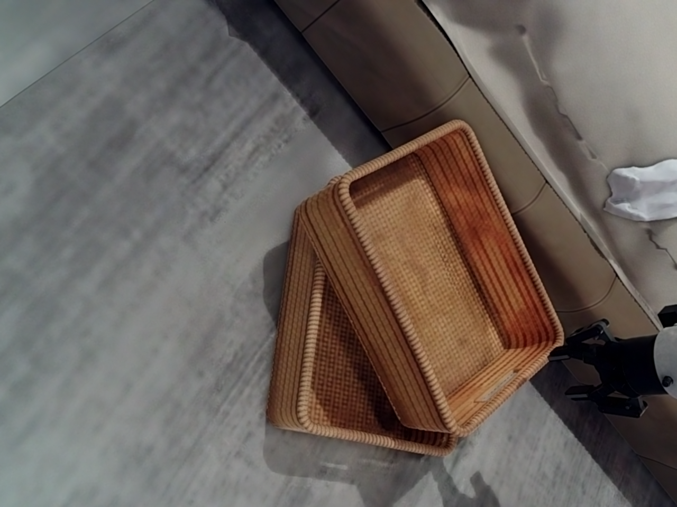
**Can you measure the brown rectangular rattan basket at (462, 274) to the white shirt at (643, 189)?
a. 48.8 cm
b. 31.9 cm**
b

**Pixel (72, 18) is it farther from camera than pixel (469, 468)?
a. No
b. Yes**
a

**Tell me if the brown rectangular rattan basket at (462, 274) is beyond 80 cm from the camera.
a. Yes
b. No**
a

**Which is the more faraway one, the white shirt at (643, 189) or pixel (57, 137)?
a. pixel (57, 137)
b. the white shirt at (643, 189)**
b

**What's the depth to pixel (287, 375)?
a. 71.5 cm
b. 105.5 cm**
b

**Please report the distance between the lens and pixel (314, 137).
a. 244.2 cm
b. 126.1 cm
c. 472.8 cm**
b

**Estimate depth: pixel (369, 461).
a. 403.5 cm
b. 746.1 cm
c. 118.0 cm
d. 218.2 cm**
c

